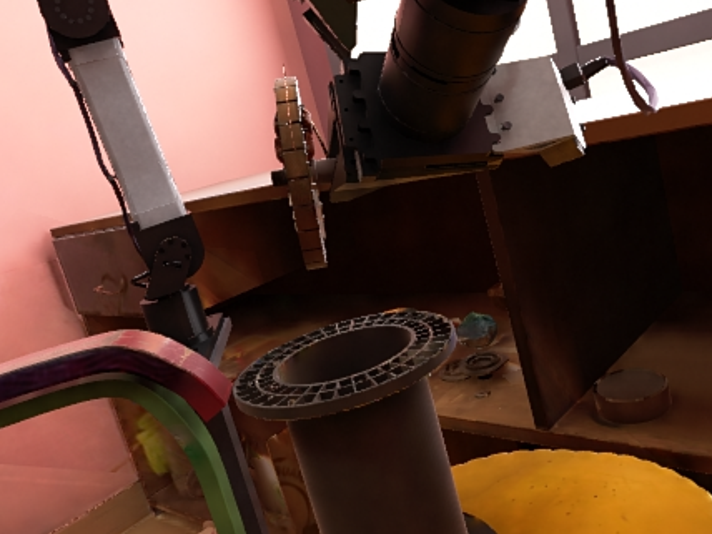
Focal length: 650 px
[INFO] sensor-to-brown motor stator at [288, 125] distance: 38.2cm
[INFO] real distance the brown motor stator at [288, 125] to the round tin at [644, 403]: 51.3cm
[INFO] more distant of the round tin at [644, 403] / the spot at [200, 498]: the spot at [200, 498]
[INFO] est. distance the spot at [702, 133] to the spot at [704, 107]: 48.2cm
[INFO] the spot at [200, 498] ↔ the spot at [285, 252] distance: 67.4cm
